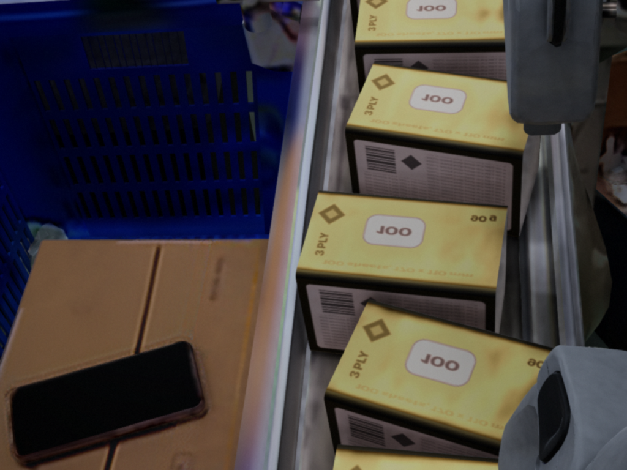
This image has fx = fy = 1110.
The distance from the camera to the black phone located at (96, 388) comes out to 967 millimeters.
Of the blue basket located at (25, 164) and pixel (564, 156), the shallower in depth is pixel (564, 156).
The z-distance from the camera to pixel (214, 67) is 1291 millimeters.
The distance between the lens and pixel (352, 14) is 873 millimeters.
